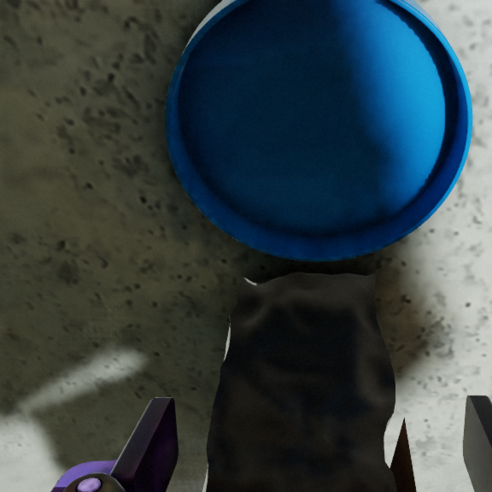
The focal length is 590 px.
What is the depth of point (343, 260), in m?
0.235
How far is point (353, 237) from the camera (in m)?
0.221
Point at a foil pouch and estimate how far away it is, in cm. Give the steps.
Position in the image: (305, 354)
Opposite edges: (219, 381), (395, 381)
Apparent span = 395 − 219 = 176 px
Physical span ≈ 5.8 cm
Distance = focal length × physical span ÷ apparent span = 590 × 5.8 ÷ 176 = 19.4 cm
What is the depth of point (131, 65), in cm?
18.6
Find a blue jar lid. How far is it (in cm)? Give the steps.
Position in the image: (243, 129)
Opposite edges: (165, 130), (472, 130)
Apparent span = 472 − 165 = 307 px
Physical span ≈ 9.8 cm
Distance = focal length × physical span ÷ apparent span = 590 × 9.8 ÷ 307 = 18.8 cm
